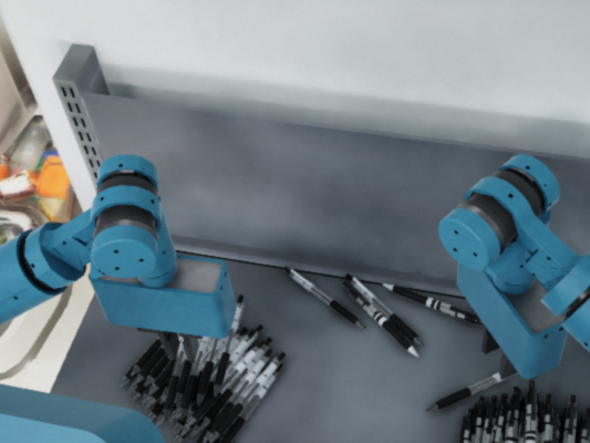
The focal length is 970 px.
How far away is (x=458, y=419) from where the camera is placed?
1.115 meters

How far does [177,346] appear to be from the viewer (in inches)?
44.83

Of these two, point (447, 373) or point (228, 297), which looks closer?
point (228, 297)

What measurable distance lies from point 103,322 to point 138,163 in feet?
1.369

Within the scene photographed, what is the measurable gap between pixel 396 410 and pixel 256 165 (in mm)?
332

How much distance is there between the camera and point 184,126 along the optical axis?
1.133m

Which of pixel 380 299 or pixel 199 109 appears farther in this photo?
pixel 380 299

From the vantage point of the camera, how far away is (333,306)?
1215 millimetres

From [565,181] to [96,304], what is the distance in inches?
24.02

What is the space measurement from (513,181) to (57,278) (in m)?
0.419

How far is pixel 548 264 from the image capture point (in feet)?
2.701

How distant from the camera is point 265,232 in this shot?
4.130ft

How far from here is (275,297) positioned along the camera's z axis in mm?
1242

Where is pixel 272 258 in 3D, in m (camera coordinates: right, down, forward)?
(-0.029, 0.049, 1.276)

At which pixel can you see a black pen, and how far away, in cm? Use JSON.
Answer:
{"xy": [463, 313], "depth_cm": 118.9}

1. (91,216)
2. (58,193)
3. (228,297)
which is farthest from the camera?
(58,193)

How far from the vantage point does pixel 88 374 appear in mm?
1196

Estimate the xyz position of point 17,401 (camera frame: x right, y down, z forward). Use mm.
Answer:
(-103, 67, 359)
